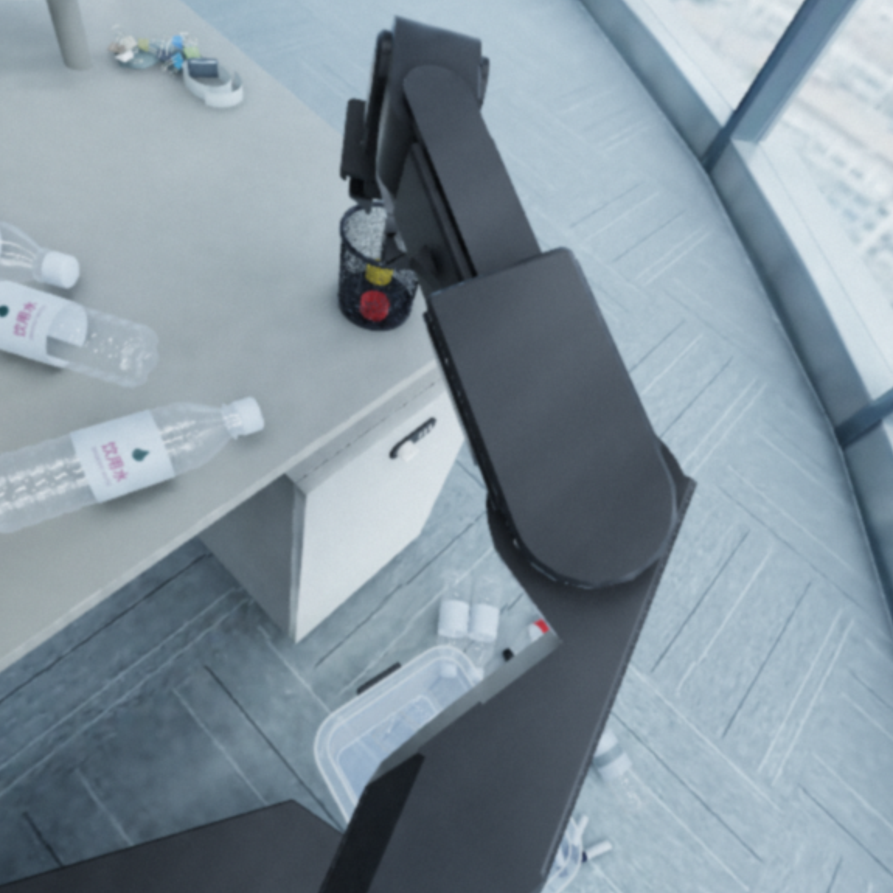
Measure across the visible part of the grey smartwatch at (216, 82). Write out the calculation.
True span ~ 7.1 cm
Opposite edges: (185, 82), (241, 82)
Span in pixels = 241 - 185 = 56 px
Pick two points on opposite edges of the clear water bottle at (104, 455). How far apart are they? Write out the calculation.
True span ~ 5.8 cm
Opposite edges: (94, 425), (118, 496)
Span in pixels = sqrt((118 - 94)**2 + (496 - 425)**2) = 75 px
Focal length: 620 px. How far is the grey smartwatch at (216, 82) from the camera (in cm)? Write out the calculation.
Depth = focal length * true span / span in pixels = 620 * 7.1 / 56 = 78.6 cm
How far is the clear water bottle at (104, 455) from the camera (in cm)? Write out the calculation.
Depth = focal length * true span / span in pixels = 620 * 5.8 / 75 = 47.9 cm
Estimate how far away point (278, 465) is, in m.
0.565
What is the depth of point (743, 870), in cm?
118.1
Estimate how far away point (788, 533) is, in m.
1.626
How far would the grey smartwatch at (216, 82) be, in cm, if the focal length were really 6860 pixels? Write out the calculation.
Depth = focal length * true span / span in pixels = 6860 * 7.1 / 56 = 869.8 cm
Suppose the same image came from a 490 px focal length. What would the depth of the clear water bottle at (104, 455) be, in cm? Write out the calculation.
Depth = focal length * true span / span in pixels = 490 * 5.8 / 75 = 37.9 cm
